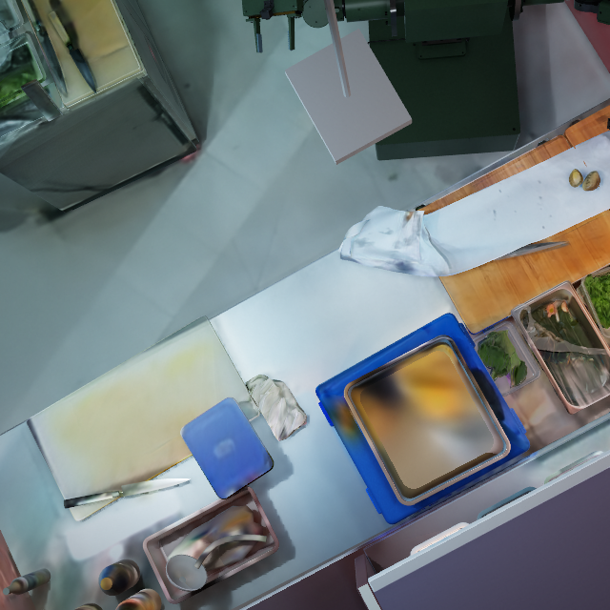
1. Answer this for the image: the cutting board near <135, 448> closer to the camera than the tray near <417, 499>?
Nope
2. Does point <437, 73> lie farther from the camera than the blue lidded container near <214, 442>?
Yep
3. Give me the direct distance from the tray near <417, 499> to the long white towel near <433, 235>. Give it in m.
0.74
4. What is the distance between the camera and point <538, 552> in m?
1.96
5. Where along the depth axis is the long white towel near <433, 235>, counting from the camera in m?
2.48
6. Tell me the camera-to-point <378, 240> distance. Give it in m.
2.53
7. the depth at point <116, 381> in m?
2.56
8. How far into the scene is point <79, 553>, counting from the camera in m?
2.53
